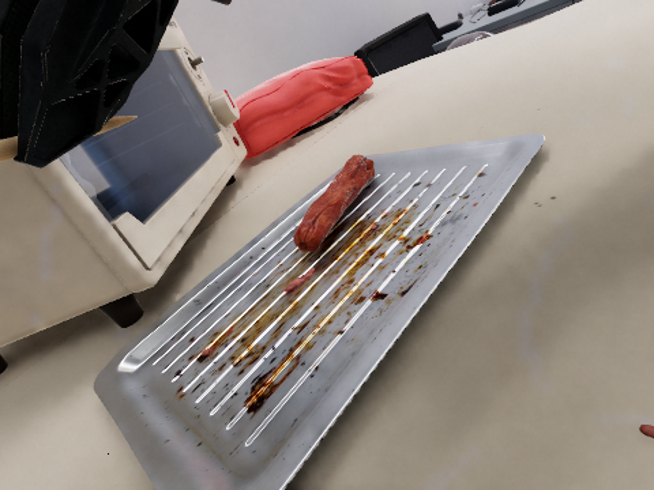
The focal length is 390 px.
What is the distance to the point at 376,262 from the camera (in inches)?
6.79

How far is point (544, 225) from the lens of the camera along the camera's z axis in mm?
148

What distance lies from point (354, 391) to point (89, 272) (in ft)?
0.568

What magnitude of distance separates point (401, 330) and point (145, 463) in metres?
0.089

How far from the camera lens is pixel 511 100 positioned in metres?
0.285

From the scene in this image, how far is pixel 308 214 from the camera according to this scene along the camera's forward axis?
0.208 metres

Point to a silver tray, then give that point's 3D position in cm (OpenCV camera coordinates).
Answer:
(260,398), at (-2.2, 5.2, 13.2)

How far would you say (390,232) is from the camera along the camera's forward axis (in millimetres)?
192

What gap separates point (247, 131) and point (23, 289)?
0.320m

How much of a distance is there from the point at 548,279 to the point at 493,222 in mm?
45

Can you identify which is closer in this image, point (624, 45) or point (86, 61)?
point (86, 61)

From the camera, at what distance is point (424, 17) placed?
1321 mm

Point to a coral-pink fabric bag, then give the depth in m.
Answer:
(318, 91), 0.505 m

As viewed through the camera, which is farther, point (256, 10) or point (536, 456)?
point (256, 10)

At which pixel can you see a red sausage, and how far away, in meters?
(348, 187), 0.229 meters

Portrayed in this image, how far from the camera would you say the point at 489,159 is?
0.692 feet

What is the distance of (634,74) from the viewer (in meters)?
0.230

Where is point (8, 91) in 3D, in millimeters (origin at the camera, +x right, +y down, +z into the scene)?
(-82, -39, 99)

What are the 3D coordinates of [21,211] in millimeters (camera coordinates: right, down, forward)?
(-153, -17, 193)

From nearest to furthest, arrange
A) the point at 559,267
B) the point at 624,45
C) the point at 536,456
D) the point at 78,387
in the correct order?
the point at 536,456 < the point at 559,267 < the point at 78,387 < the point at 624,45
